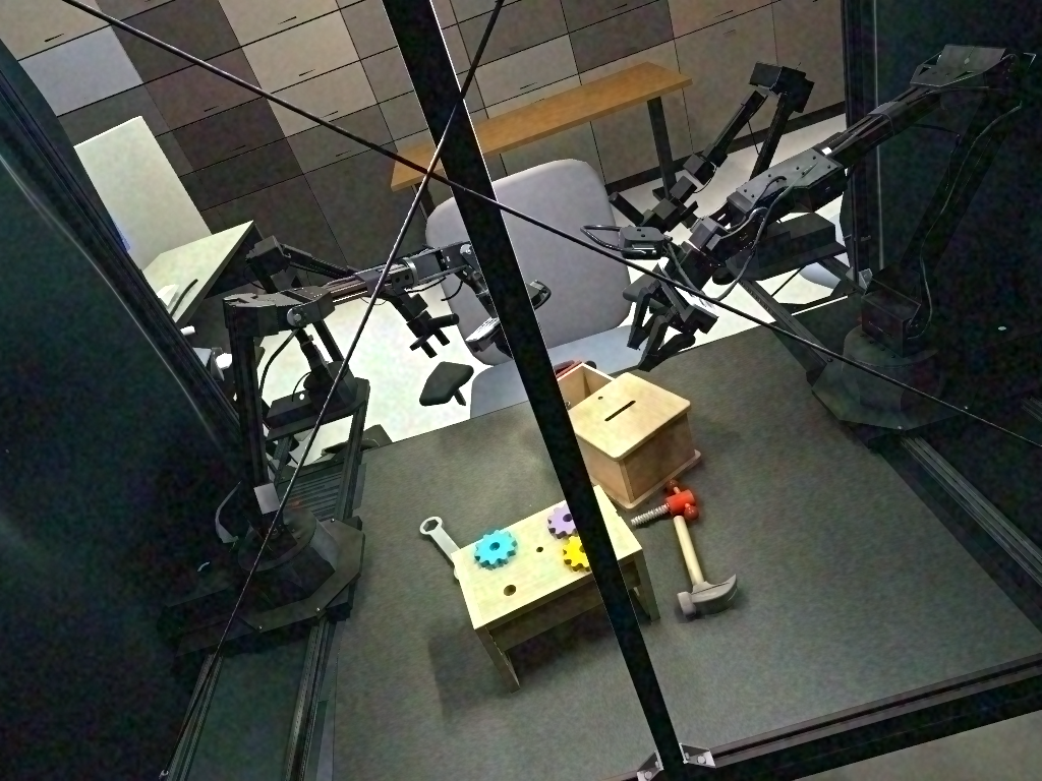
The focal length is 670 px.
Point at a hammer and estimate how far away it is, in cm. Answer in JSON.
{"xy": [713, 600], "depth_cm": 78.7}
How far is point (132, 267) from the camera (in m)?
1.079
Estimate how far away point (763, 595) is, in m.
0.801
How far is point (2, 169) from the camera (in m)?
0.900
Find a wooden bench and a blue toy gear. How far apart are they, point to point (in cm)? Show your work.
Wooden bench: pixel (509, 617), depth ≈ 73.8 cm
Blue toy gear: pixel (494, 539), depth ≈ 82.0 cm
Offset across the image ≈ 7.1 cm
Depth offset = 82.0 - 73.8 = 8.2 cm
Straight-line distance = √(offset across the image² + depth offset²) = √(7.1² + 8.2²) = 10.8 cm
